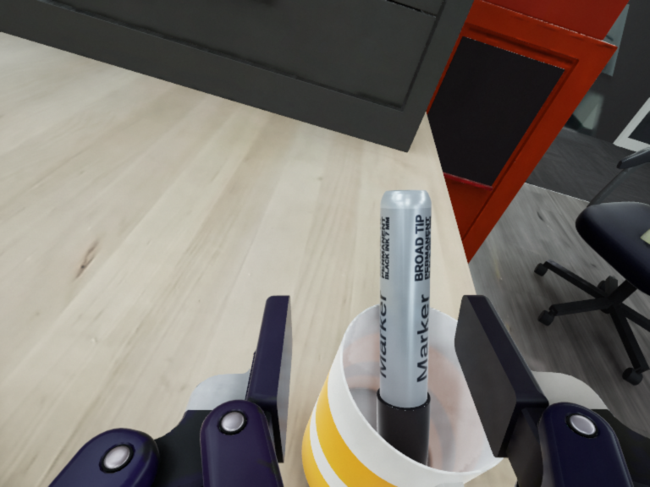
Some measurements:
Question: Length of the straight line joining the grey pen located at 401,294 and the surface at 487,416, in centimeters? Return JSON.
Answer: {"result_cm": 6.4}

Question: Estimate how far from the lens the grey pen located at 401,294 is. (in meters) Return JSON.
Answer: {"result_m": 0.153}

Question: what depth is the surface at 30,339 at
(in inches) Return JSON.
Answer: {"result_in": 8.0}

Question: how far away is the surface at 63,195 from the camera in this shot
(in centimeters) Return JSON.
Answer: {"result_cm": 29.1}

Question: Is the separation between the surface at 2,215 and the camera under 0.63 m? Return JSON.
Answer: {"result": true}

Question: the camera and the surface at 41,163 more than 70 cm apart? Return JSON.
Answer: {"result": false}

